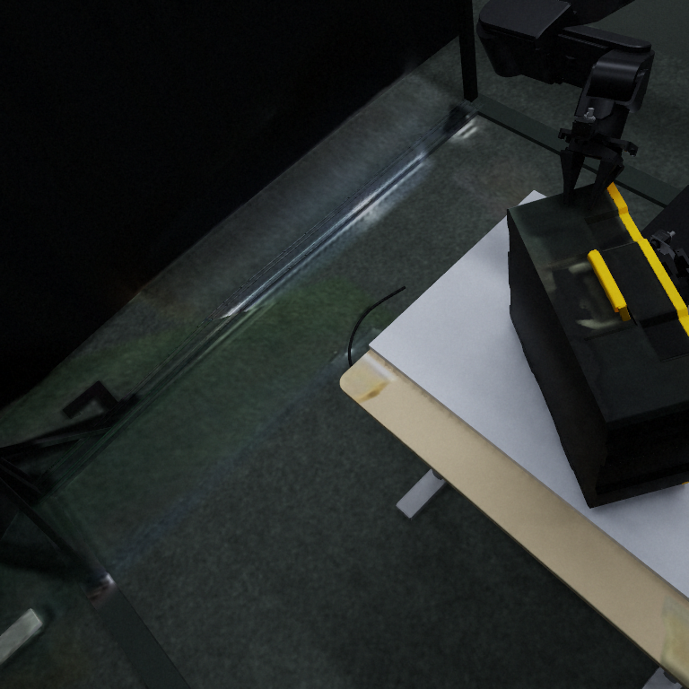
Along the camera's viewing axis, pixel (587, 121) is 0.95 meters out.
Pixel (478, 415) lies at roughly 1.28 meters from the camera.
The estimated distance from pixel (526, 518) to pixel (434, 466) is 0.18 meters.
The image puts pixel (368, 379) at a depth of 1.38 meters.
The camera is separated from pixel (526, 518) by 1.18 meters.
